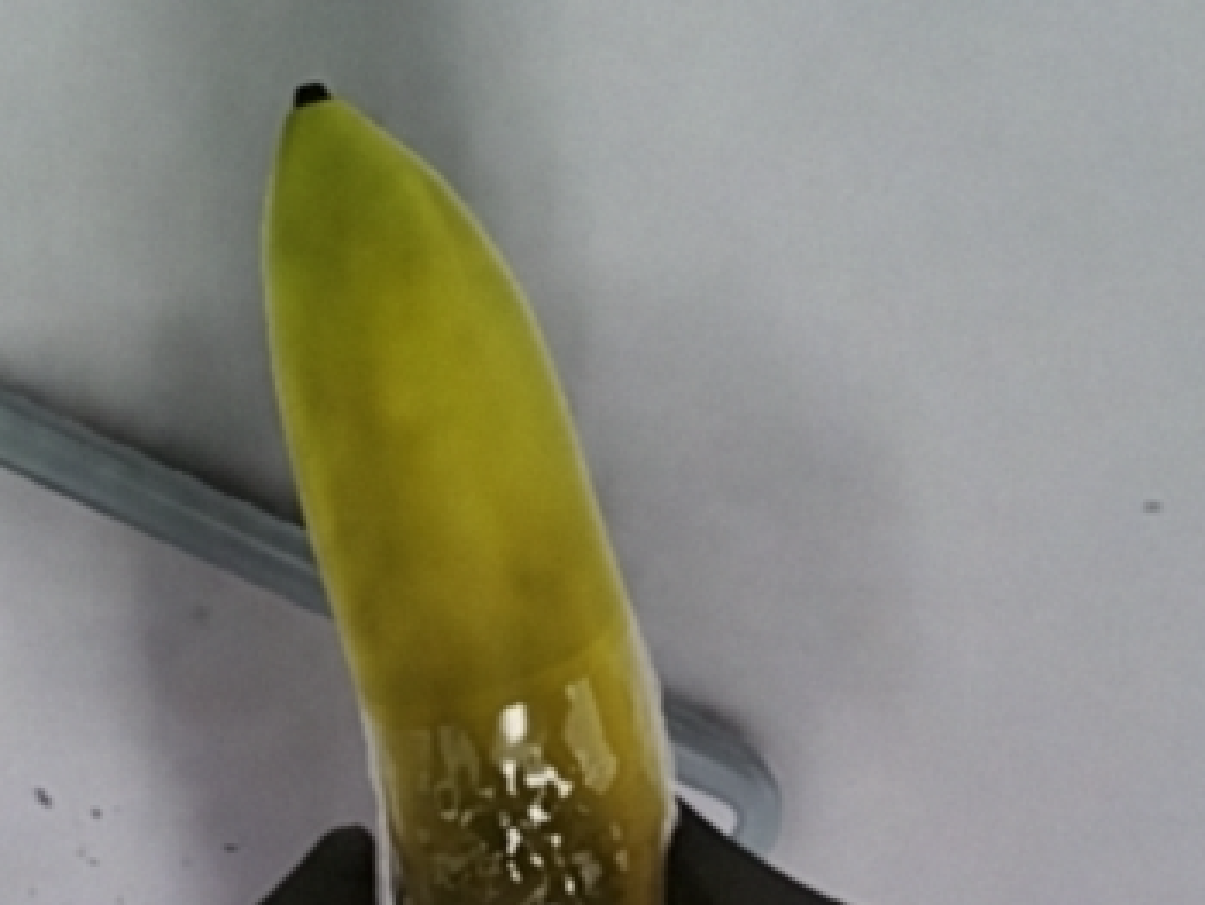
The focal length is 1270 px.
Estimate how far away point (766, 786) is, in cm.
22.8
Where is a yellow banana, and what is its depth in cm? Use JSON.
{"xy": [552, 810], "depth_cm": 13.9}
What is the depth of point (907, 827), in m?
0.24
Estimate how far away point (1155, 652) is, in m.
0.24
